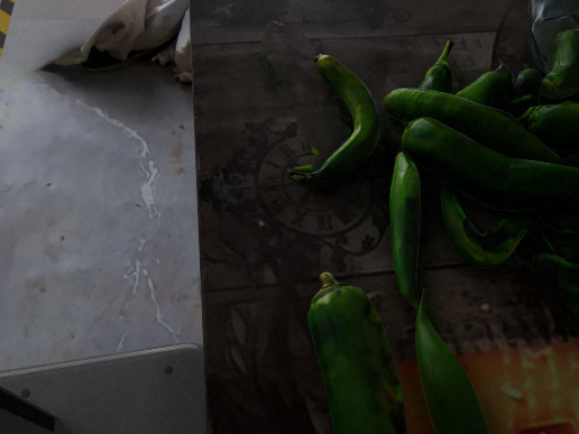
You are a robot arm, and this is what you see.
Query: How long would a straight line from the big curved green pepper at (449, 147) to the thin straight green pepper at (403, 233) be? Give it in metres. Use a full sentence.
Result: The vector from the big curved green pepper at (449, 147) to the thin straight green pepper at (403, 233) has a length of 0.058 m.
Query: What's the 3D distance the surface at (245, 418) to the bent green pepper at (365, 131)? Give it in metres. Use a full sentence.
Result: The direct distance between the surface at (245, 418) and the bent green pepper at (365, 131) works out to 0.176 m.
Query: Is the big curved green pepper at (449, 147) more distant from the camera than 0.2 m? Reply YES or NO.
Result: YES
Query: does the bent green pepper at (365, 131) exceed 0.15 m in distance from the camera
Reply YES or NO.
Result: YES
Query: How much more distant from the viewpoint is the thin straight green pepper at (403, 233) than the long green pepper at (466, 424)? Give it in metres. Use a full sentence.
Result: Compared with the long green pepper at (466, 424), the thin straight green pepper at (403, 233) is farther from the lens by 0.059 m.
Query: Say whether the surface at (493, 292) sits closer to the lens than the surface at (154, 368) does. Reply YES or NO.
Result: YES
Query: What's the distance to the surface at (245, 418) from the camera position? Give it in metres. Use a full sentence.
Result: In this image, the depth of the surface at (245, 418) is roughly 0.221 m.
